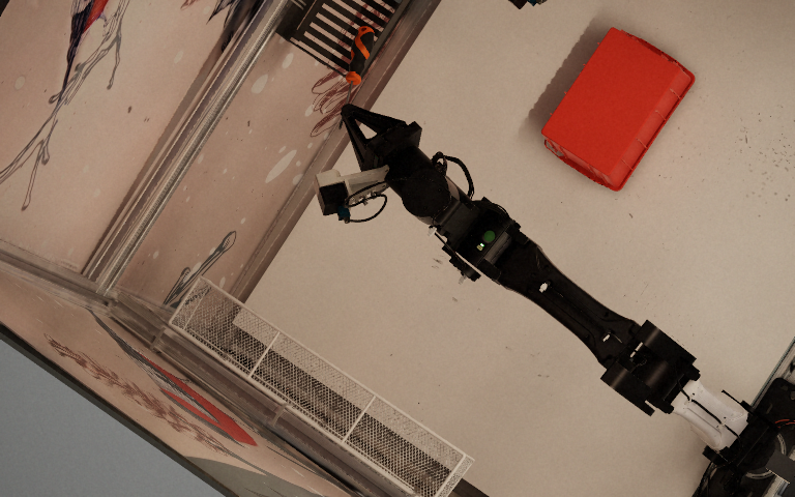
How far into the scene is the red bin, counting from the camera?
=> 11 ft.
depth from camera for the white wire basket at (342,444)
=> 11 ft.
How far is it from the black basket at (299,8) over to the white wire basket at (342,444)?
=> 2 ft.
